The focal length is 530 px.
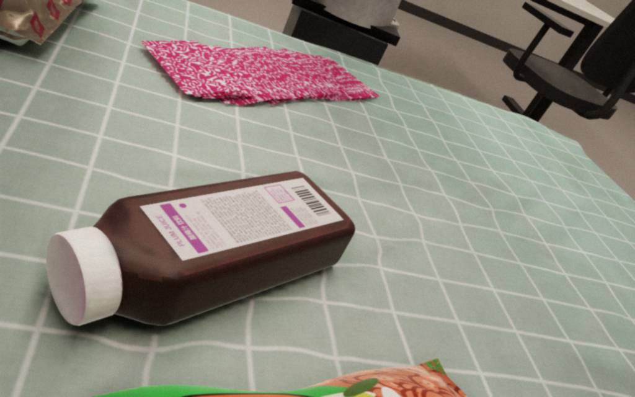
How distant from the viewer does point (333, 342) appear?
289 millimetres

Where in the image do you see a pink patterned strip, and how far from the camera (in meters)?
(324, 76), 0.573 meters

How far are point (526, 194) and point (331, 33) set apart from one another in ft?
1.270

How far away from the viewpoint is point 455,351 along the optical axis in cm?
32.2

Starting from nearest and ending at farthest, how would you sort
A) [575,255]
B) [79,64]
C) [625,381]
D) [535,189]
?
[625,381], [79,64], [575,255], [535,189]

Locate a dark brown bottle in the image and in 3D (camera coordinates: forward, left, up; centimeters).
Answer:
[188,235], at (25.1, 6.1, -1.7)

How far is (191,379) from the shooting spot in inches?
9.33

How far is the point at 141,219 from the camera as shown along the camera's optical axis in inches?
9.76

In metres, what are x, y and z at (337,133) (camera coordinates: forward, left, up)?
(0.493, -0.018, 0.061)

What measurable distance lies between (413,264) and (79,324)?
0.227 meters

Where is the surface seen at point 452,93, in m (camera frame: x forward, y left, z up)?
(0.728, -0.185, 0.143)

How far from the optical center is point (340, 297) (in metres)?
0.318

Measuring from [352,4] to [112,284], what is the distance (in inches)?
25.40

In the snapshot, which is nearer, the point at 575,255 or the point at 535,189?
the point at 575,255

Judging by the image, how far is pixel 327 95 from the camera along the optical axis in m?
0.542

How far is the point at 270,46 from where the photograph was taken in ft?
1.954

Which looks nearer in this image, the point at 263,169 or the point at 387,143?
the point at 263,169

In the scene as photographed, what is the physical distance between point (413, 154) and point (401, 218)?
12.6 cm

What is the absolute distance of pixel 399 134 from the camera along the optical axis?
54.8 centimetres
